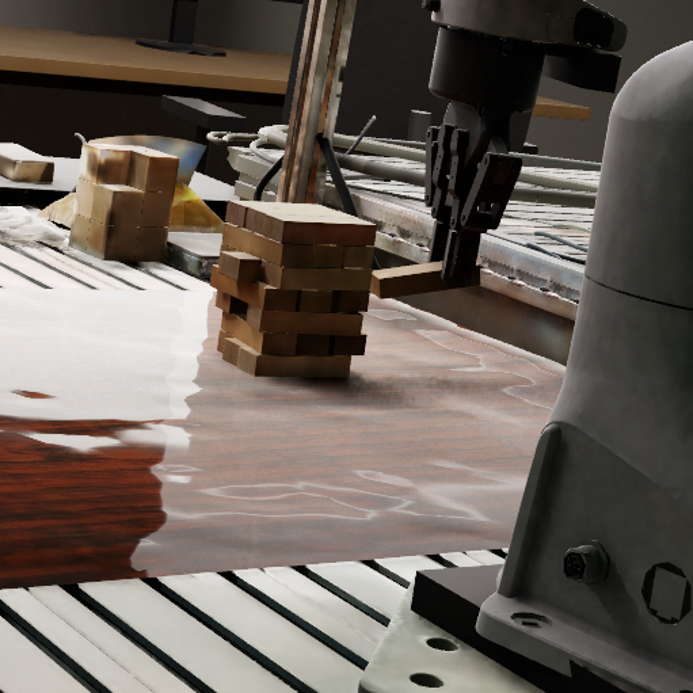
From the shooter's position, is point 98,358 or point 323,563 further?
point 98,358

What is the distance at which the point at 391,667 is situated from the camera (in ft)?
2.563

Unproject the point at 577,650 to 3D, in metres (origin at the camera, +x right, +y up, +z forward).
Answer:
(0.088, -0.116, 0.763)

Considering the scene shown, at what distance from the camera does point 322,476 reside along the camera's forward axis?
3.627 ft

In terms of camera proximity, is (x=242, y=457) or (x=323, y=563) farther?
(x=242, y=457)

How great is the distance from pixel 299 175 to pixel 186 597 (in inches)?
35.23

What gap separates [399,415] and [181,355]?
0.564 feet

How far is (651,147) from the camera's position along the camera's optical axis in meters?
0.769

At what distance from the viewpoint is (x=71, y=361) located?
1.296m

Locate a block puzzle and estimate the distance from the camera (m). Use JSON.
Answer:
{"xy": [111, 217], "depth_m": 1.670}

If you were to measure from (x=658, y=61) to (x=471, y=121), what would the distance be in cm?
59.3

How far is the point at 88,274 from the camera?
1613 millimetres

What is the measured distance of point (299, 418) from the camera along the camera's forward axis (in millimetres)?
1230

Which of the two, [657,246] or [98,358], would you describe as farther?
[98,358]

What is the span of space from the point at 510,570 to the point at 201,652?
0.428 ft

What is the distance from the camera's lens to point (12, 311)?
1.427 m

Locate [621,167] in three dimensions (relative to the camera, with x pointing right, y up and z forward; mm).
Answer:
(107, 70, 784)

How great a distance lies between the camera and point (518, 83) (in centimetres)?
136.1

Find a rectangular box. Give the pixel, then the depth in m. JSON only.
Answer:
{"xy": [29, 164], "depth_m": 1.924}
